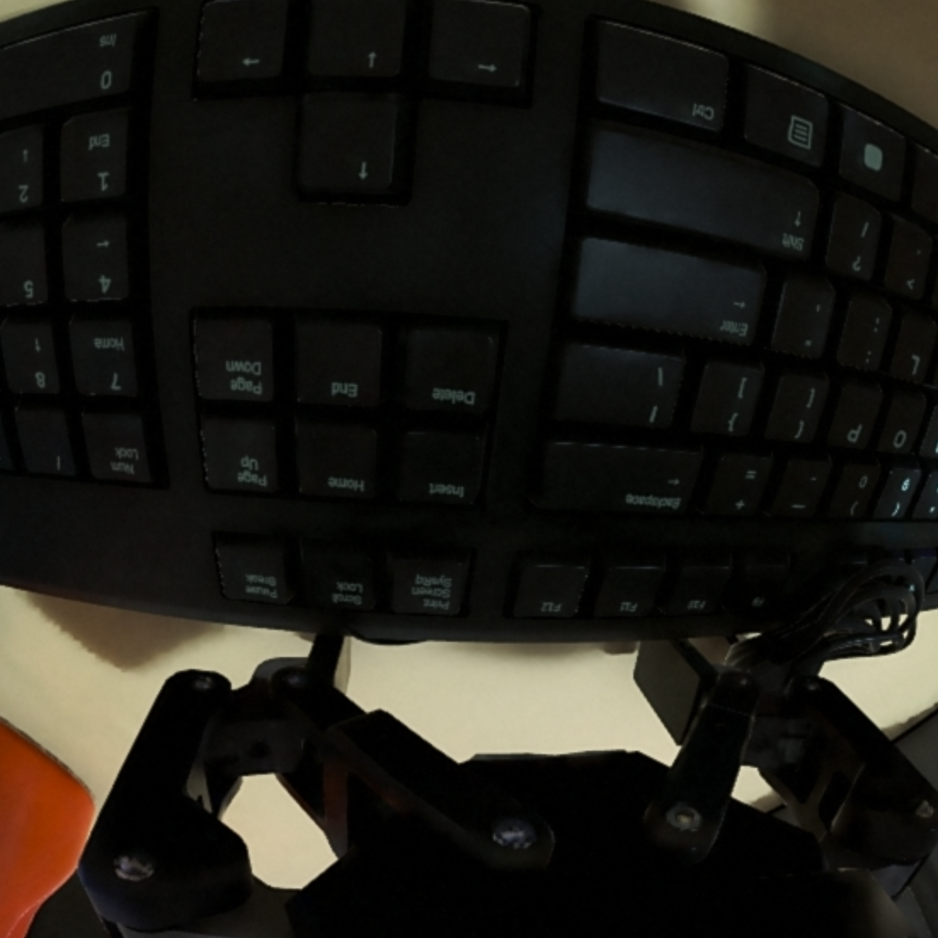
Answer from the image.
Do you know how far the fingertips are from the spot at pixel (930, 746)? Roughly is fine.
Answer: 12 inches.
The spot at pixel (118, 722), relative to the gripper: left side or right side?
Answer: Left.
gripper pushed 1 inch where it points... still short of the spot at pixel (477, 749)?
Answer: No.
How far does the camera sit from the spot at pixel (118, 722)? Roughly is fine.
Answer: 7 inches.
